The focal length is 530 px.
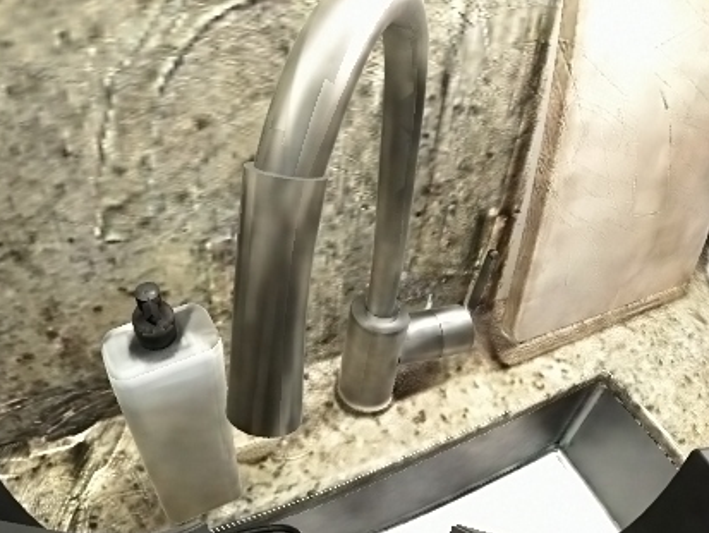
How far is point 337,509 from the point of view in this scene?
1.402 ft

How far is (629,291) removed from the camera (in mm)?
591

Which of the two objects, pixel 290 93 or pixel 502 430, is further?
pixel 502 430

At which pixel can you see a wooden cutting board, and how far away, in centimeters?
(601, 238), 50.8 centimeters

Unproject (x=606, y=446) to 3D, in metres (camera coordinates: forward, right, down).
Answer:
(0.542, 0.293, 0.200)

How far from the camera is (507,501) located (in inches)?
21.81

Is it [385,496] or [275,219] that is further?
[385,496]

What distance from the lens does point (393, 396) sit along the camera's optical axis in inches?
18.53

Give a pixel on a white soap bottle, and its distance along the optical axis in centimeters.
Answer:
[179, 463], 30.4 centimeters

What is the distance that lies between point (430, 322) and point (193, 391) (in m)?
0.217

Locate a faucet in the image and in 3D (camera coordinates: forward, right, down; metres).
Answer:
[443, 332], at (0.429, 0.073, 0.053)

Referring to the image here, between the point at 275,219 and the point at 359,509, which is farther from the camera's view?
the point at 359,509

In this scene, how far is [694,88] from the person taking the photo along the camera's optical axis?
0.460 metres

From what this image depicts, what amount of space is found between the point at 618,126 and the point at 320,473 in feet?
1.315

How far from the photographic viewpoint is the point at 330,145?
150 mm

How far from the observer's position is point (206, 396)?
282mm

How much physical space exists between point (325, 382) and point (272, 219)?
1.154 feet

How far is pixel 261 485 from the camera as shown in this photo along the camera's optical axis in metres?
0.386

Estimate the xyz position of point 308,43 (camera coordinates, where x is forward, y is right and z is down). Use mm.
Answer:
(147, -13, -65)

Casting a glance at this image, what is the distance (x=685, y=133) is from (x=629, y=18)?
0.181 meters
